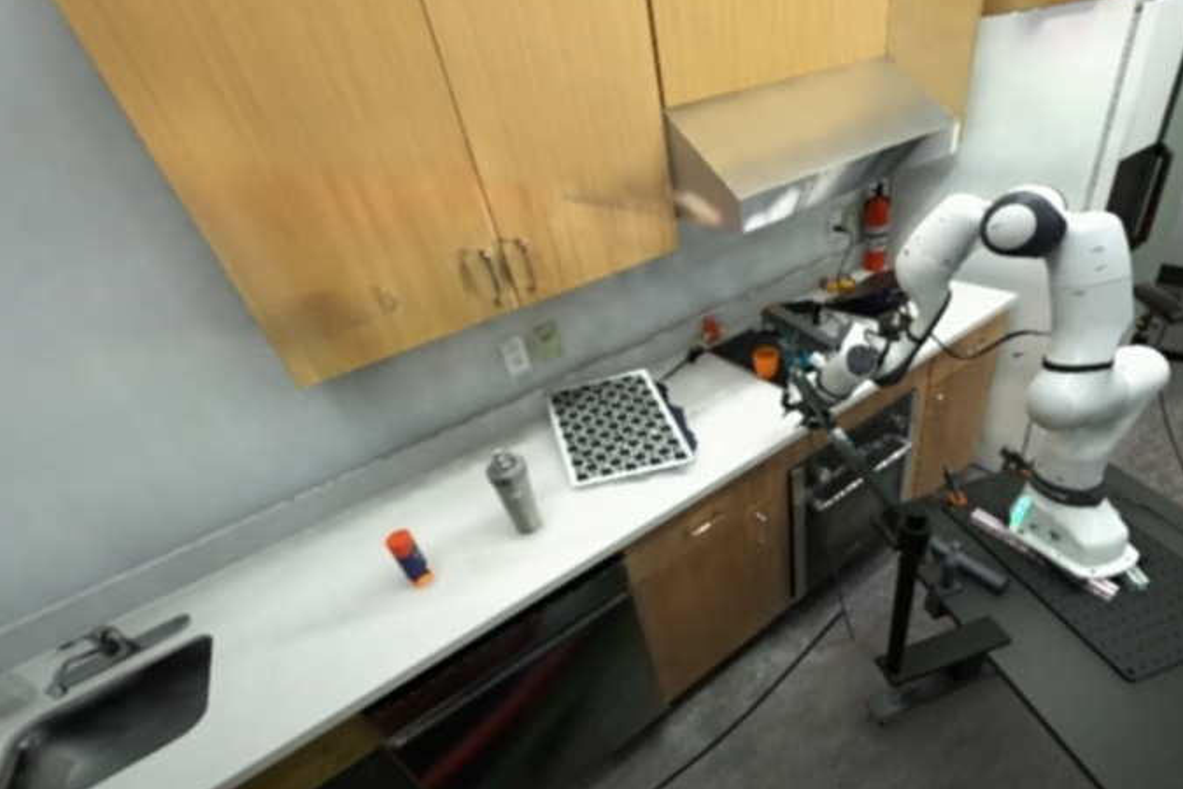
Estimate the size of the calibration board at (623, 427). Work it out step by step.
Actual size ≈ 32.4 cm
Endpoints: (559, 442), (671, 416)
Size in the image = √((671 - 559)² + (442 - 416)²) = 115 px
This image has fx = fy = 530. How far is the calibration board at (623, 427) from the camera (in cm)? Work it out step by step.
Distance from the camera = focal length × actual size / size in the image = 530 × 32.4 / 115 = 149.3 cm
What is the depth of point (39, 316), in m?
1.007
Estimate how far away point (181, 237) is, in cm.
107.4
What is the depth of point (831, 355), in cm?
104.2
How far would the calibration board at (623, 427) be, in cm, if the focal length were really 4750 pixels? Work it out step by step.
Distance from the camera = focal length × actual size / size in the image = 4750 × 32.4 / 115 = 1338.3 cm
